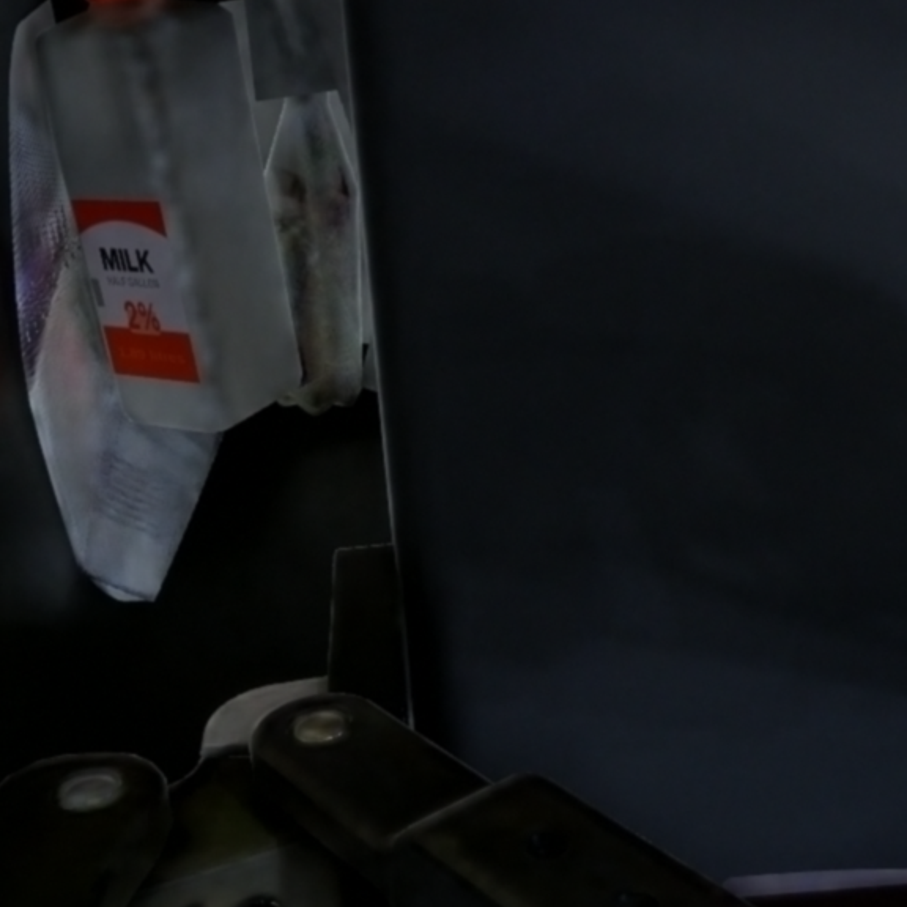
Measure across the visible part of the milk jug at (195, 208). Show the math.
Physical size: about 10.6 cm
Endpoints: (77, 231), (267, 195)
Size in pixels = sqrt((267 - 77)^2 + (231 - 195)^2) = 193 px
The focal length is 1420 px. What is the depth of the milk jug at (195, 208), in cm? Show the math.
Distance from the camera = focal length * physical size / size in pixels = 1420 * 10.6 / 193 = 78.0 cm
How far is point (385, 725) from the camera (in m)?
0.117
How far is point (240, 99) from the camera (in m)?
0.774
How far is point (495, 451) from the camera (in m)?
0.148
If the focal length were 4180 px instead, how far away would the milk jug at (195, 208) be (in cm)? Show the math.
Distance from the camera = focal length * physical size / size in pixels = 4180 * 10.6 / 193 = 229.6 cm
